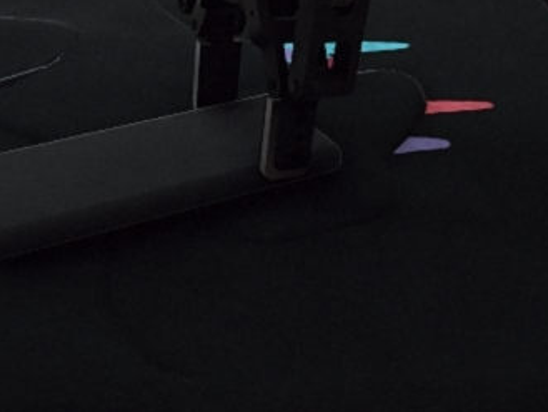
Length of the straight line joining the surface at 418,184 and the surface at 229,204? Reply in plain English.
That's roughly 9.0 cm.
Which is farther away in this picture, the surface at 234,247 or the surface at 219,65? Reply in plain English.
That's the surface at 219,65.
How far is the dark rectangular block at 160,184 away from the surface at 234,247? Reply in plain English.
That's roughly 4.3 cm.
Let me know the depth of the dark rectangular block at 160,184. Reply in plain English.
Roughly 37.4 cm.
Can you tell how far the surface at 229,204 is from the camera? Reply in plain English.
39.0 cm, roughly.
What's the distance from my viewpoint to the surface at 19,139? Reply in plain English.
Close to 44.4 cm.
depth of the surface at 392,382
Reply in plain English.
Around 29.5 cm.
